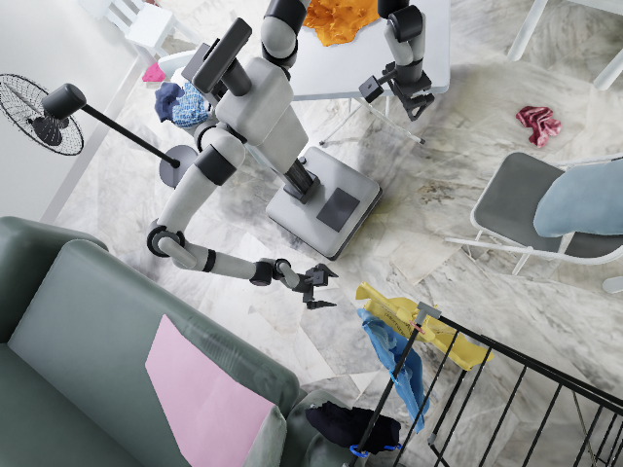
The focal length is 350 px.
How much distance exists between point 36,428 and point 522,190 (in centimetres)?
222.9

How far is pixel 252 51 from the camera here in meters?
2.408

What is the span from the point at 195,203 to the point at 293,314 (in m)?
1.276

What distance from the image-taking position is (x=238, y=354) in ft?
5.129

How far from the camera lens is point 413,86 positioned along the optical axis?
0.753 meters

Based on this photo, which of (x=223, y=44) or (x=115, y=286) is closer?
(x=223, y=44)

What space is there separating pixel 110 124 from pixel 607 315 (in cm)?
257.9

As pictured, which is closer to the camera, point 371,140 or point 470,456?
point 470,456

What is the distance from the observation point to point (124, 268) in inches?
72.71

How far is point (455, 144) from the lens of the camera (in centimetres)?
195.2

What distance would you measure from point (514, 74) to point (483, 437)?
189.7cm

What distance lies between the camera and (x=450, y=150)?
76.87 inches

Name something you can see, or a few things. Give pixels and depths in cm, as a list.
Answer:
- standing fan [54, 101]: 152.8 cm
- grey folding chair [504, 201]: 143.3 cm
- light blue cushion [576, 197]: 119.2 cm
- red cloth [533, 120]: 185.3 cm
- black drying rack [427, 308]: 102.8 cm

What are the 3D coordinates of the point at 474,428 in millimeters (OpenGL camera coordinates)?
(777, -930, -1670)

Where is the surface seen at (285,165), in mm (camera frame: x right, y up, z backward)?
(-90, 236, -1222)

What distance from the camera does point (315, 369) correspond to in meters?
1.898

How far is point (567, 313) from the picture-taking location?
65.73 inches

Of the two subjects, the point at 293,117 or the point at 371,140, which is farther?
the point at 371,140
